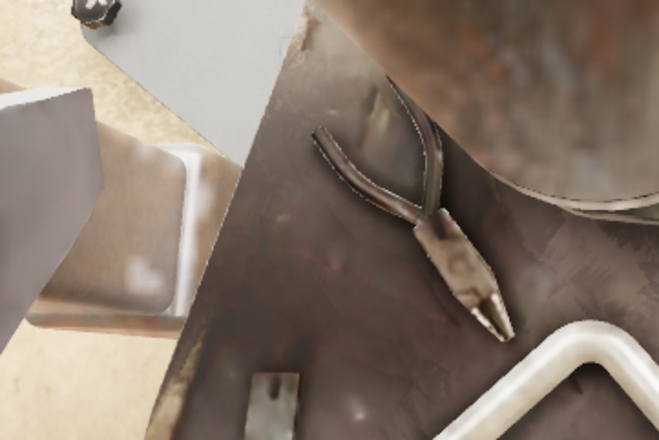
Q1. lateral delta fingertips to the dark pliers at (466, 285)
No need to be exact. Tell me briefly.
A1. Around 1 centimeter right.

Q2. quick one: wrist camera frame, up or down for the fingers to point at the dark pliers at (466, 285)
Tell me briefly.
A2. Needs to go down.

Q3. Move the end effector until it points at the flat grey metal strip at (274, 420) — how far in each direction, sideways and vertical? No need to be exact. Tell me briefly.
A3. I'd say 8 centimeters left and 25 centimeters down.

